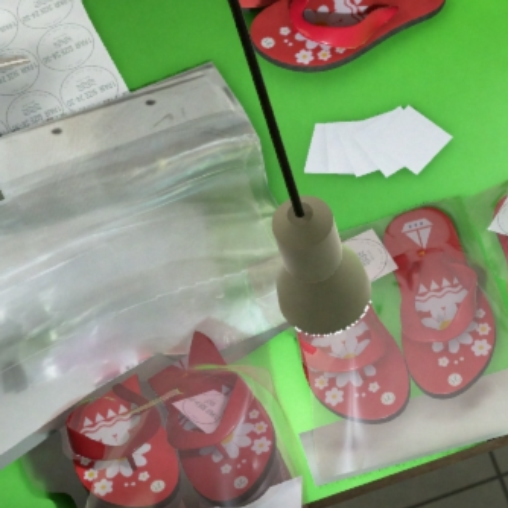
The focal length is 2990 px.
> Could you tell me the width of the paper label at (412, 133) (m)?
0.05
